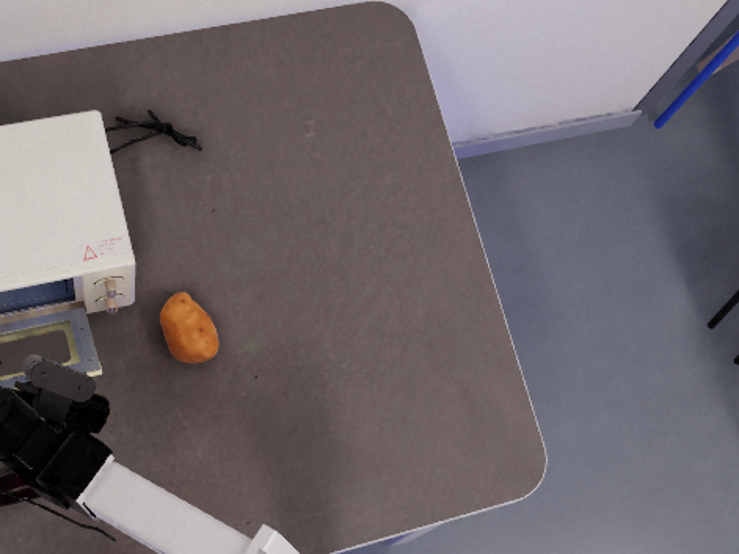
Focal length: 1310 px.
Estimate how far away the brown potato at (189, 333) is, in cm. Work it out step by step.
Real size ~ 9.7 cm
Opposite edges: (171, 296), (203, 361)
Size in the image = sqrt((203 - 171)**2 + (361 - 296)**2) = 72 px
Distance = focal length * real size / size in the image = 1310 * 9.7 / 72 = 176.5 cm
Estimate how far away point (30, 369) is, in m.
1.413
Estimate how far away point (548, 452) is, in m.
2.614
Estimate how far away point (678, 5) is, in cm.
236.4
